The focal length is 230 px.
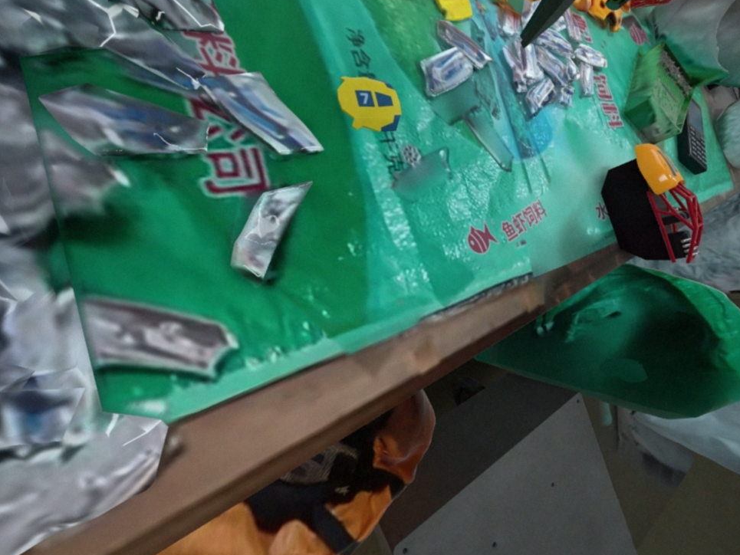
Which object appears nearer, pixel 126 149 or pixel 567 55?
pixel 126 149

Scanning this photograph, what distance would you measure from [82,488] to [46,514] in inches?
0.47

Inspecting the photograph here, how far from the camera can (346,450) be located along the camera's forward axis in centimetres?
36.0

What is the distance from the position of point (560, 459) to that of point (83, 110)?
86.3 cm

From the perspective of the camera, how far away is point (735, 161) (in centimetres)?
42.4

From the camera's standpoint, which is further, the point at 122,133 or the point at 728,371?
the point at 728,371

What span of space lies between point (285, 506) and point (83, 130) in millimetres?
435

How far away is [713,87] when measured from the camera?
17.26 inches

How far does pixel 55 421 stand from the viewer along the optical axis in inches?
3.22

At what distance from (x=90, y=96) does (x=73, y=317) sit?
10.3 cm

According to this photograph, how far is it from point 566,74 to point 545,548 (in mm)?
831

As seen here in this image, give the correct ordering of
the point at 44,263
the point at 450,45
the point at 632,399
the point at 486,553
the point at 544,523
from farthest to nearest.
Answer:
the point at 632,399
the point at 544,523
the point at 486,553
the point at 450,45
the point at 44,263

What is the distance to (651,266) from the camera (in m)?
0.84

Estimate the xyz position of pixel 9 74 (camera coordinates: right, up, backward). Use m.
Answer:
(-0.158, 0.089, -0.100)

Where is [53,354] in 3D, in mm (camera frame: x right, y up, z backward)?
(-124, -30, -90)

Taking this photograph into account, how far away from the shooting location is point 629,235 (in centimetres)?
25.5

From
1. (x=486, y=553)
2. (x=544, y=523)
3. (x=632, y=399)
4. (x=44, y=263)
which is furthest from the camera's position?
(x=632, y=399)

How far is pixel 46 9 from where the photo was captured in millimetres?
104

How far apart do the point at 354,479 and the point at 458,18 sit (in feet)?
1.88

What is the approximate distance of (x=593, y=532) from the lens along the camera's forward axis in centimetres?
54.4

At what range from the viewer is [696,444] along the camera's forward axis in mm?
1084

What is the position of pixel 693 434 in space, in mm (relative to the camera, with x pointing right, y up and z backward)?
(1458, -708, -1082)

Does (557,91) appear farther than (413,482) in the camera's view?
No
